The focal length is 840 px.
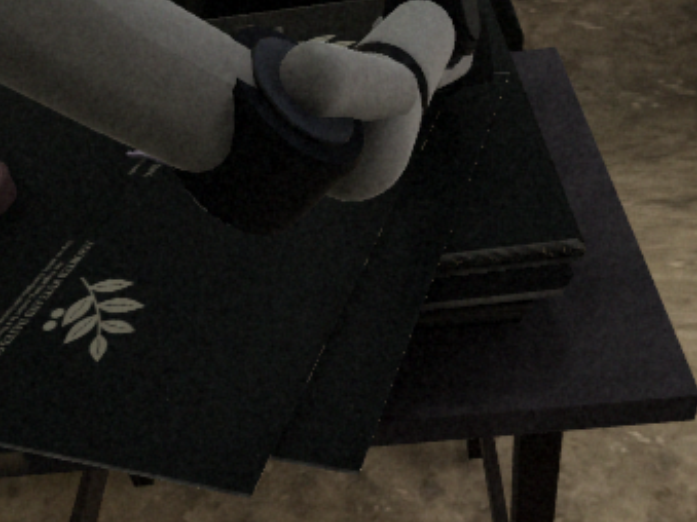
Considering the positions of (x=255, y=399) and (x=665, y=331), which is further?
(x=665, y=331)

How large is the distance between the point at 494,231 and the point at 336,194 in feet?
0.858

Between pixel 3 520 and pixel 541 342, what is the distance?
131.9cm

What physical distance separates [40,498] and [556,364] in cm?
130.7

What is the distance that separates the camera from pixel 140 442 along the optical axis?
57.1 cm

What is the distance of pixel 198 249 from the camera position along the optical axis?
2.440 feet

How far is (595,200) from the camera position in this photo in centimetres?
91.3

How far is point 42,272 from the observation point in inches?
29.30

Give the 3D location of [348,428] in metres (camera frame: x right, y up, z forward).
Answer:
(0.000, -0.115, 0.563)

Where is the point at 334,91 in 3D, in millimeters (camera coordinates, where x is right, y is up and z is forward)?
(-7, 78, 413)

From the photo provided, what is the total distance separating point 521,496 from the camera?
0.828m

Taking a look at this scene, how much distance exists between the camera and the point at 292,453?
0.551 meters

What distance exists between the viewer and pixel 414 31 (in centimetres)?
57.6

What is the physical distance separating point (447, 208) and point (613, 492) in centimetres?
99.5

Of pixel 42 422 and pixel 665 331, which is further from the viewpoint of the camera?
pixel 665 331

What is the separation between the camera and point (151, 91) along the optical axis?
15.01 inches
